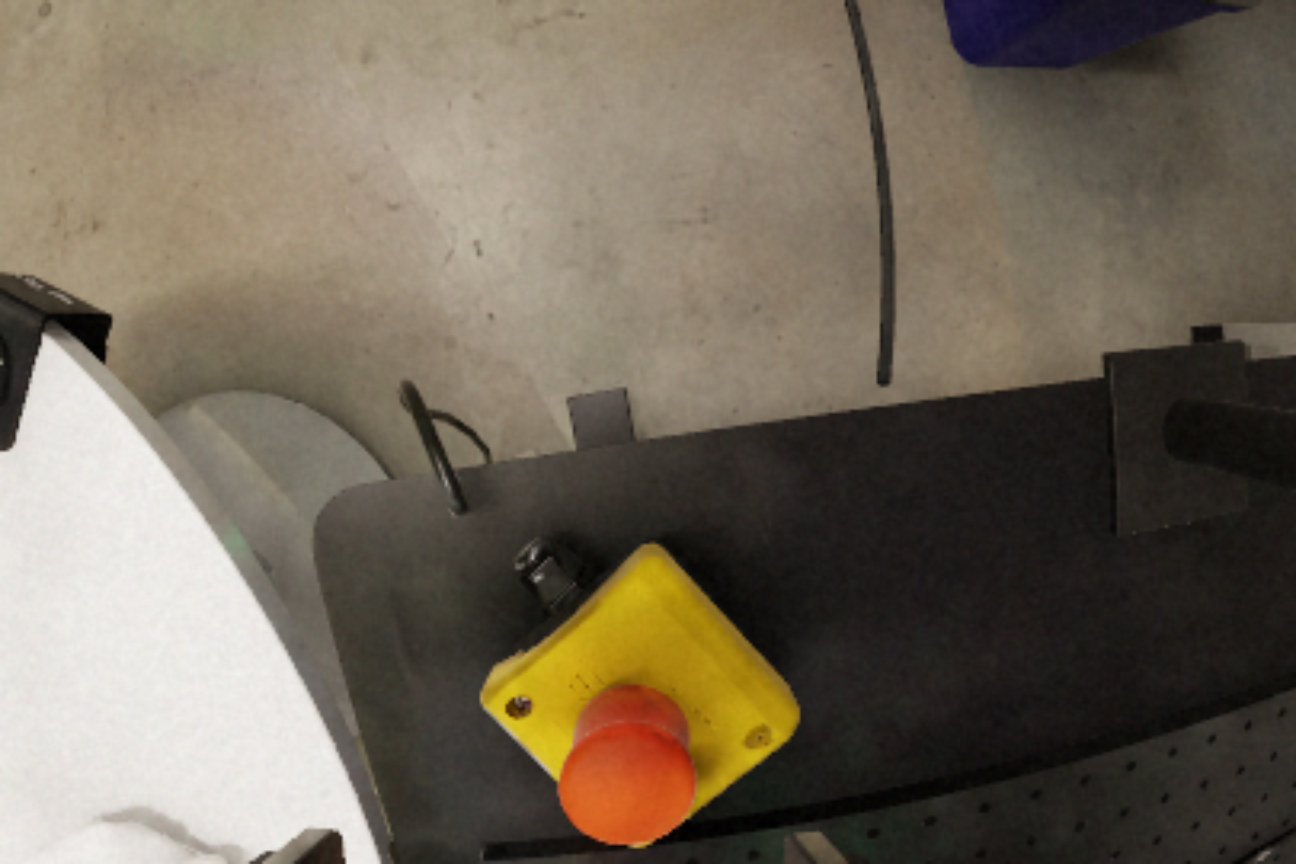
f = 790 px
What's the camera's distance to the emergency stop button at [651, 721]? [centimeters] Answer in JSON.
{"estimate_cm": 20.7}
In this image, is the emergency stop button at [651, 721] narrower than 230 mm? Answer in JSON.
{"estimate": true}
